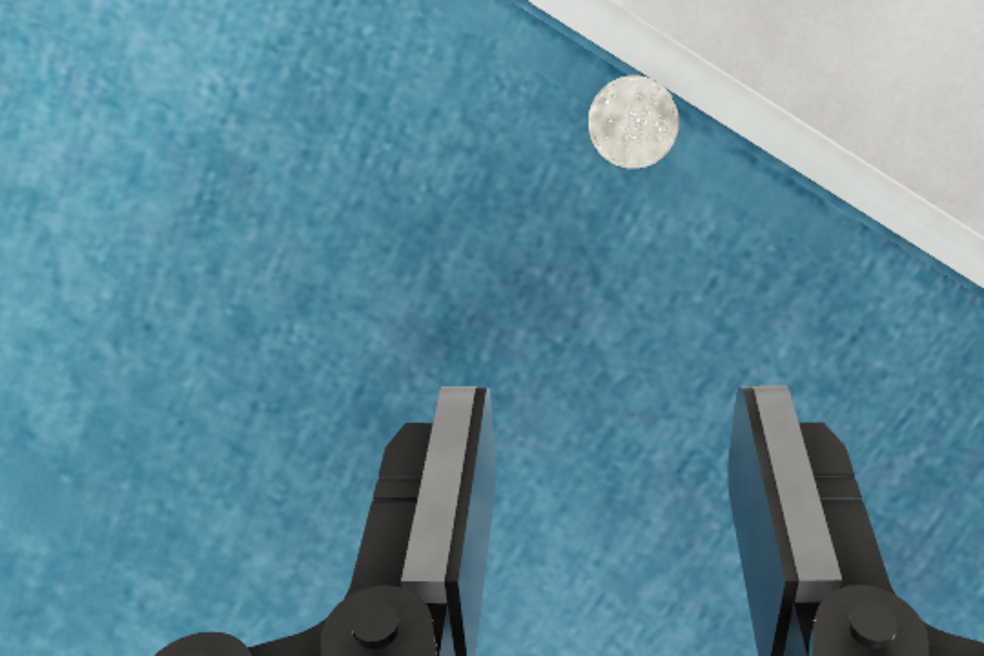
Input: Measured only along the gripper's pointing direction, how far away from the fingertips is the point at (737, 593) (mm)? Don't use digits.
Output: Ninety-seven millimetres
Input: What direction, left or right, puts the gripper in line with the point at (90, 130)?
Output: Left
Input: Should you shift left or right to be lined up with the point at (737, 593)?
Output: Right
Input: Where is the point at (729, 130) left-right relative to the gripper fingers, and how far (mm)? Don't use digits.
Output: Right: thirty-seven millimetres
